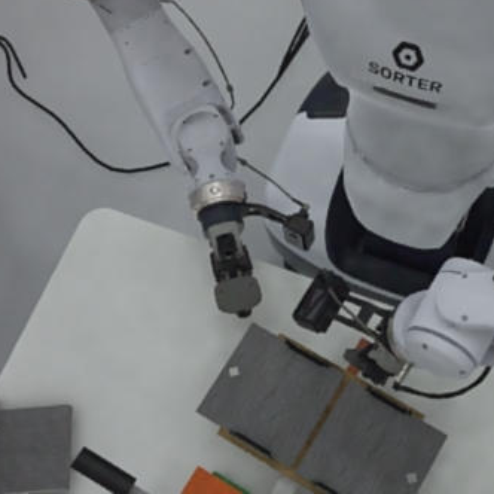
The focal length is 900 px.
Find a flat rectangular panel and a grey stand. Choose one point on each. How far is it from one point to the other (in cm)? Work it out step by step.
Flat rectangular panel: pixel (365, 426), depth ~ 113.1 cm
Grey stand: pixel (33, 451), depth ~ 118.8 cm
Offset in the image plane ~ 44.1 cm
Depth offset = 118.8 - 113.1 = 5.7 cm
Total distance = sqrt(offset in the image plane**2 + depth offset**2) = sqrt(44.1**2 + 5.7**2) = 44.5 cm
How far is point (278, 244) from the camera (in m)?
1.79
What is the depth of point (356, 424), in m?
1.13
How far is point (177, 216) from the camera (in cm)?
208.7
